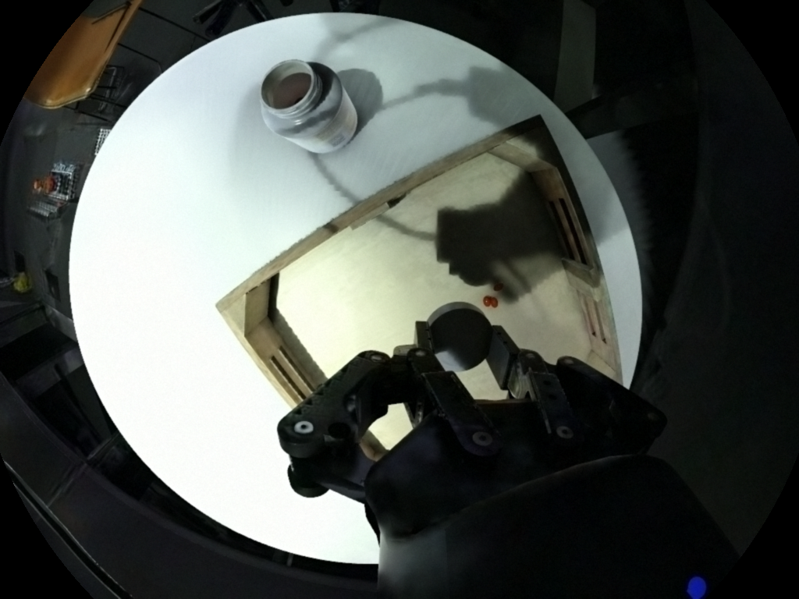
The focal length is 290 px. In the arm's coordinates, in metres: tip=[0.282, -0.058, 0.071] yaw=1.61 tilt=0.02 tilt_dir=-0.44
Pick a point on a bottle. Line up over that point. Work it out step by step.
Bottle: pixel (314, 127)
Going straight down, the gripper lands at: (438, 291)
Offset right in the picture: about -0.093 m
Offset up in the picture: about 0.121 m
Picture right, in the arm's axes = (cos(yaw), sin(yaw)) = (cos(1.61), sin(1.61)) = (-0.039, 0.999)
Picture up, in the arm's axes = (-sin(yaw), cos(yaw)) = (-0.999, -0.039)
Move = offset right * picture right + offset up * picture up = -0.093 * (-0.039, 0.999) + 0.121 * (-0.999, -0.039) = (-0.117, -0.098) m
New position = tip + move = (0.282, -0.058) + (-0.117, -0.098) = (0.165, -0.156) m
Distance to move = sqrt((-0.117)^2 + (-0.098)^2) = 0.153 m
Lined up to begin with (within 0.02 m)? 0.153 >= 0.02, so no
